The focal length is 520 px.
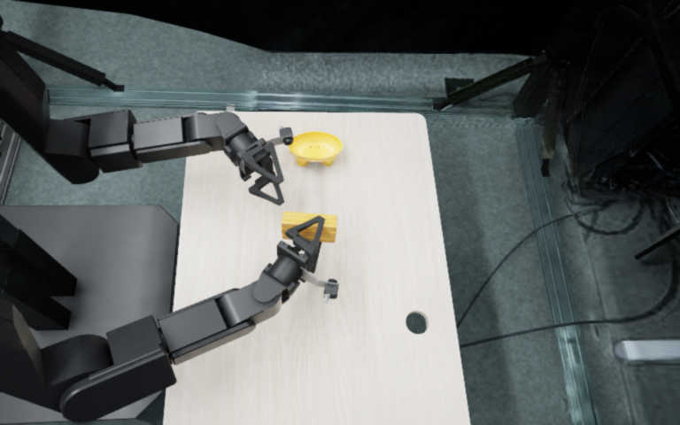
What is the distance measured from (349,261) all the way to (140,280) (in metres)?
0.669

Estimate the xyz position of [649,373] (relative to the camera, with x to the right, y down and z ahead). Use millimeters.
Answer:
(1035, 538, 1745)

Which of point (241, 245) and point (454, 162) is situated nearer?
point (241, 245)

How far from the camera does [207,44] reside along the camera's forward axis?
86.34 inches

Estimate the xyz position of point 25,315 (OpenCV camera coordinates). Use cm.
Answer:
(-75.8, 24.8, 125.6)

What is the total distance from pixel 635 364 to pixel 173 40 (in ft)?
7.009

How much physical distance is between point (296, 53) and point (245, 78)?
0.817ft

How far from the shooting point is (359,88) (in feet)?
7.087

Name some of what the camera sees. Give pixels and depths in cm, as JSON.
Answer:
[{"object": "yellow bowl", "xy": [319, 149], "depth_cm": 125.7}]

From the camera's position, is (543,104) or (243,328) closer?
(243,328)

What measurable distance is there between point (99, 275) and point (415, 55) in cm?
154.5

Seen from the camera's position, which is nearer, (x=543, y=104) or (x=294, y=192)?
(x=294, y=192)

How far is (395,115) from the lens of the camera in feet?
4.428

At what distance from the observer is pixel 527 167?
2.037 meters

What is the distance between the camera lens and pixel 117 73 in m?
2.089

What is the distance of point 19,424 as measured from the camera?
1.312m

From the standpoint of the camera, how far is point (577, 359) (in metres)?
1.723

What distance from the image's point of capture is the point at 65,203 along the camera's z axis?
183.1 centimetres
